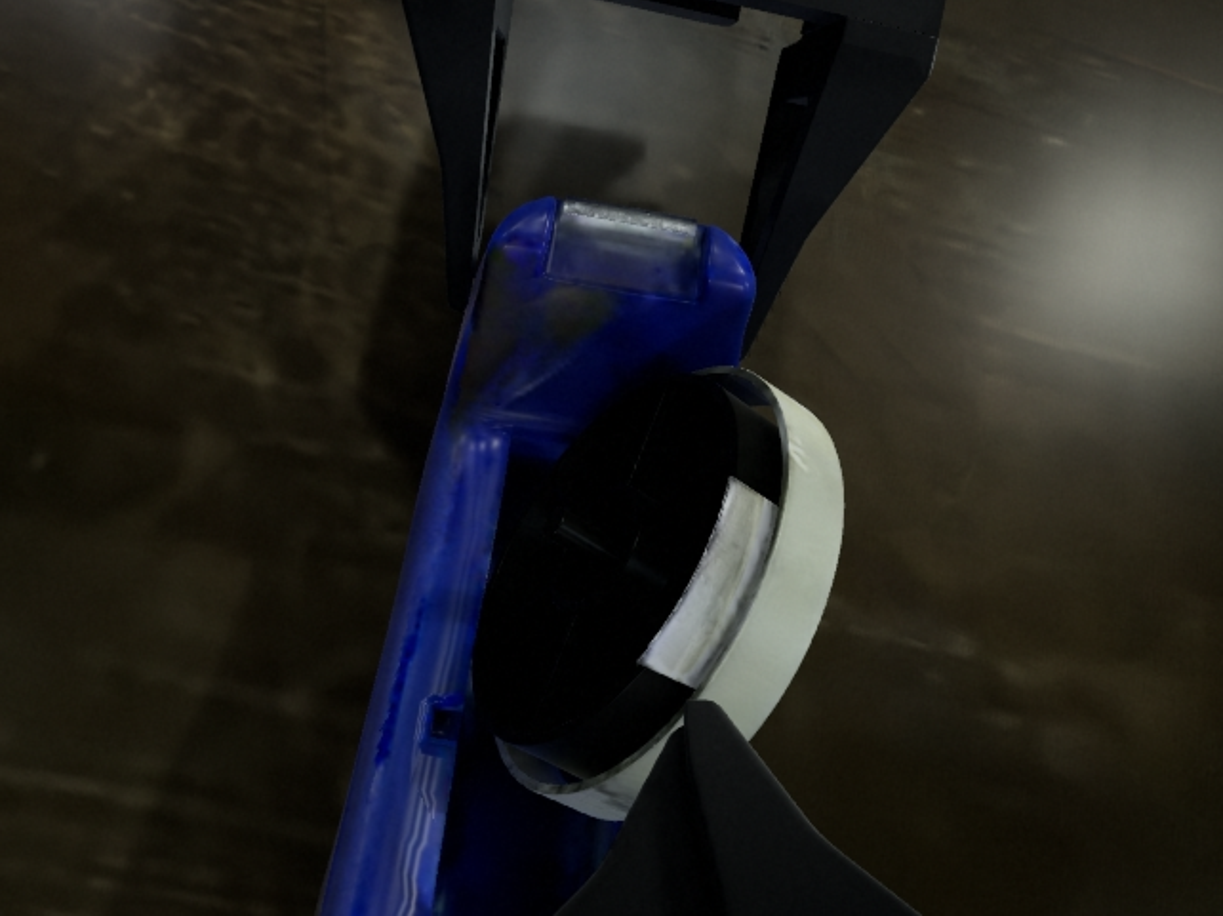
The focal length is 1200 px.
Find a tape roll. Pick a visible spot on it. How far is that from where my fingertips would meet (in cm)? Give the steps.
Where the fingertips would meet: pixel (696, 771), depth ≈ 11.4 cm
Tape roll: pixel (599, 558), depth ≈ 20.9 cm
Forward = object depth - fingertip depth = 20.9 - 11.4 = 9.5 cm
Right of the fingertips ≈ -1.4 cm
Down from the fingertips ≈ -0.5 cm
Distance = √(forward² + right² + down²) = √(9.5² + (-1.4)² + (-0.5)²) = 9.6 cm
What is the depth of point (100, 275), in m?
0.309
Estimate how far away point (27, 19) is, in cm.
32.1
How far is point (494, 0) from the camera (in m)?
0.224
